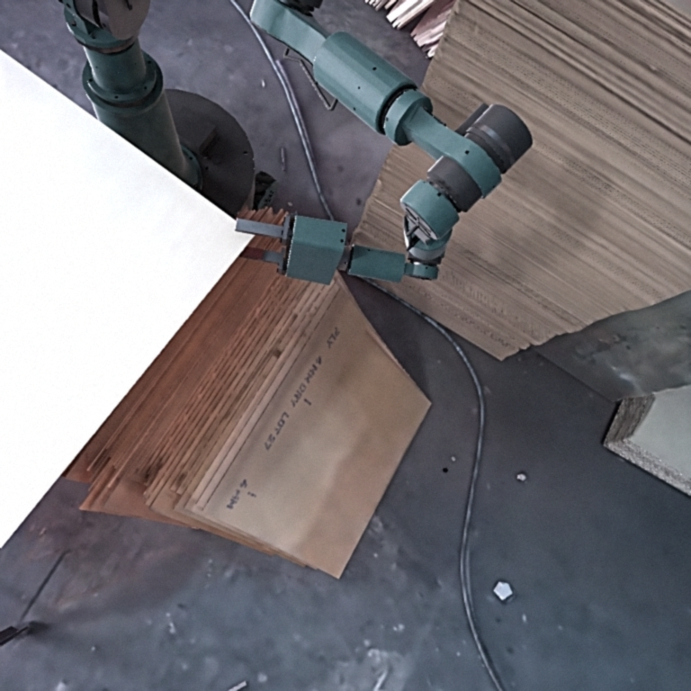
Estimate depth: the point at (631,421). Measure in meters. Answer: Roughly 1.77 metres from the viewpoint.
What is the depth value of the leaning brown panel @ (312,473)? Measure in meters. Answer: 1.46 metres.
The leaning brown panel @ (312,473) to the point at (208,539), how far? Measure in meters. Answer: Estimated: 0.41 metres.
which of the point at (208,539) and the point at (189,443) does the camera see from farther away Answer: The point at (208,539) is the farther one.
I'd like the distance from the camera to the point at (332,157). Measure in meters. Answer: Close to 1.94 metres.
